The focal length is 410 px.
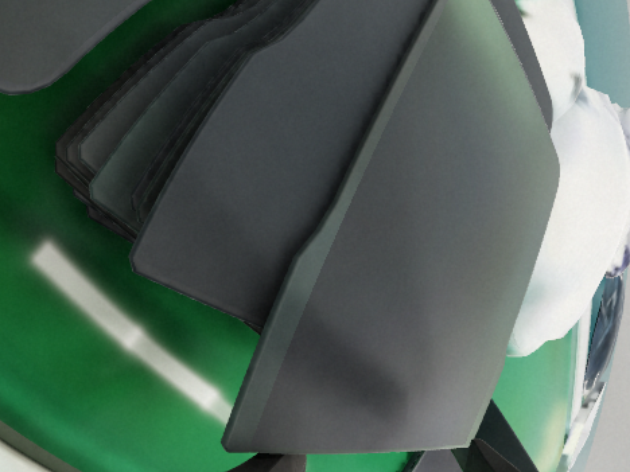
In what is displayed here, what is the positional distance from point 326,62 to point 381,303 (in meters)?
0.058

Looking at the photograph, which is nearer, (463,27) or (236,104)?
(236,104)

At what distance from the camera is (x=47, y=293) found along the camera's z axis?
95 millimetres

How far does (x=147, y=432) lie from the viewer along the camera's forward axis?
119 mm

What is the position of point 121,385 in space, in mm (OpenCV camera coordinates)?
(-61, 44, 112)

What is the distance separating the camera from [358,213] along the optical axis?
0.088 metres

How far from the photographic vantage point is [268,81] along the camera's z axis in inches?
2.85

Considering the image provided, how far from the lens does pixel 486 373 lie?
15.4cm

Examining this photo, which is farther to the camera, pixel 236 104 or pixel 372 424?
pixel 372 424

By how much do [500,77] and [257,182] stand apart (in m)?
0.095

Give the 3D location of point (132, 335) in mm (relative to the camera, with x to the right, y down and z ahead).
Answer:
(-56, 28, 113)

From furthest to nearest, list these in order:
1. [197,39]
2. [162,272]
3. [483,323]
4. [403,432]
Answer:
[483,323], [403,432], [197,39], [162,272]

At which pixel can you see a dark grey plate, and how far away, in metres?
(422, 335), 0.114 metres

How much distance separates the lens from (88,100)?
0.095 metres

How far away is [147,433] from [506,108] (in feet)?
0.539

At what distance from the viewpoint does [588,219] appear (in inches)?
9.20

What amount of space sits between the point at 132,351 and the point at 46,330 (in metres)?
0.028

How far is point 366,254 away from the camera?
92 millimetres
